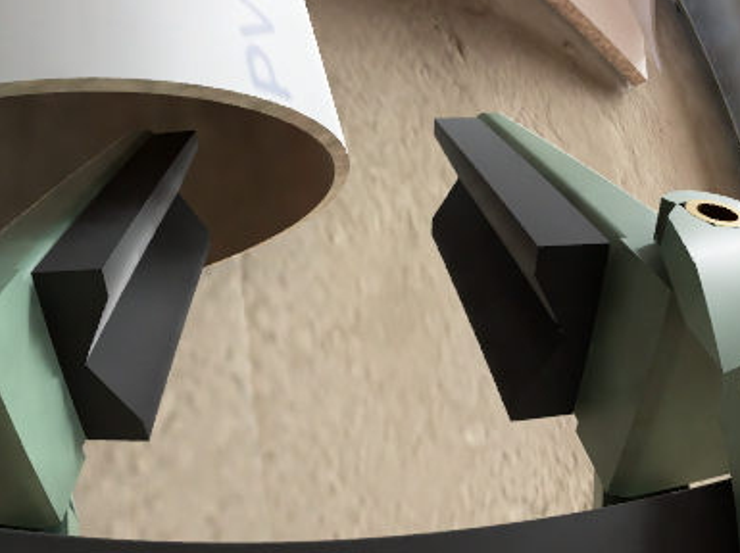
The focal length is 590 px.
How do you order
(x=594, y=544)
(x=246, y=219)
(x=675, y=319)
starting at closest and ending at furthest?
(x=594, y=544), (x=675, y=319), (x=246, y=219)

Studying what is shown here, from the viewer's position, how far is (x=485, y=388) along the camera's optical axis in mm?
212

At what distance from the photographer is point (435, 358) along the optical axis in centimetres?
20.3

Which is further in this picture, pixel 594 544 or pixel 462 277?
pixel 462 277

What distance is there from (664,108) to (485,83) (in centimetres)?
18.6

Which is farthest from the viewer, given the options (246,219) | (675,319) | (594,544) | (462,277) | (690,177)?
(690,177)

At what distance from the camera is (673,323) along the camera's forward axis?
1.72 inches

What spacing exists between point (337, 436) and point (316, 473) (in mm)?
13

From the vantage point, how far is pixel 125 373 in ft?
0.20

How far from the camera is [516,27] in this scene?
0.933ft

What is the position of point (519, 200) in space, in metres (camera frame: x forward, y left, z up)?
(0.062, -0.016, 0.008)

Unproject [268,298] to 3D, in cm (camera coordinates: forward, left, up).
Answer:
(17.4, 3.0, -0.7)

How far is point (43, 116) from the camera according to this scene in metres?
0.14

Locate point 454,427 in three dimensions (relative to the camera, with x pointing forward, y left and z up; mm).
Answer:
(200, -30, -52)

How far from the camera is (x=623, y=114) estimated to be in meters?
0.32

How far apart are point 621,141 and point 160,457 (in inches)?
11.40

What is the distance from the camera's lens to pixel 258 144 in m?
0.13

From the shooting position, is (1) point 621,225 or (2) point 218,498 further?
(2) point 218,498

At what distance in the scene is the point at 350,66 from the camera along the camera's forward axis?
0.21 meters

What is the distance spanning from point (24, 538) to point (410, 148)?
20.9 cm

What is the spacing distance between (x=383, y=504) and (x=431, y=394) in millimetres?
41

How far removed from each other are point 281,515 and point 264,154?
10.1 centimetres

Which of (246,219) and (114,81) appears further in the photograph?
(246,219)
